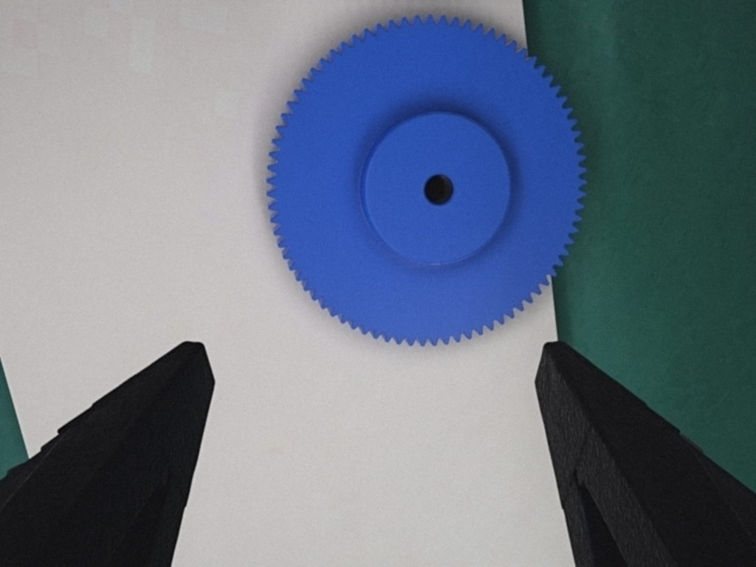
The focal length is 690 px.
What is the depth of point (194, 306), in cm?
26.3
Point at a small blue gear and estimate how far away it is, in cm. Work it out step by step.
Location: (390, 134)
Edges: (416, 15), (436, 345)
Apparent size = sqrt((436 - 416)^2 + (345 - 15)^2) = 331 px
True size ≈ 12.0 cm
Depth = focal length * true size / apparent size = 690 * 12.0 / 331 = 25.0 cm
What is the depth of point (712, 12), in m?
0.292
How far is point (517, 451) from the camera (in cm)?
29.8
